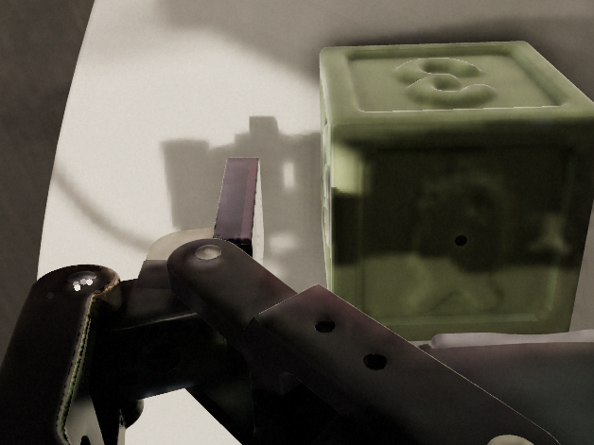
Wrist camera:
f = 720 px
The additional distance from the camera to point <341, 32>, beyond point <353, 232>, is 0.034 m.
Point <79, 114> is at a depth of 0.192 m.
The vector from point <79, 114> to point <536, 88> has a length of 0.116 m.
The range from the camera to point <246, 402> is 0.115 m.
